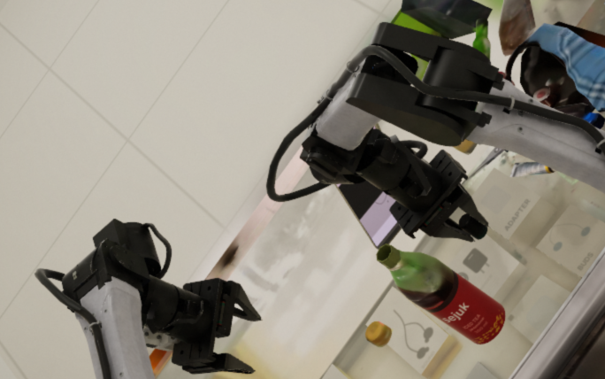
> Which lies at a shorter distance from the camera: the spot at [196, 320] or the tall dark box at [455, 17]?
The spot at [196, 320].
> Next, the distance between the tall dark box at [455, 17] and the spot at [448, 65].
0.58 m.
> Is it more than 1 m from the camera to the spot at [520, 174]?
Yes.
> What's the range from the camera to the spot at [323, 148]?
2.03 m.
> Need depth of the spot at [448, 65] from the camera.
1.81 m.
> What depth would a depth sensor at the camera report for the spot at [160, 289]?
2.04 m.
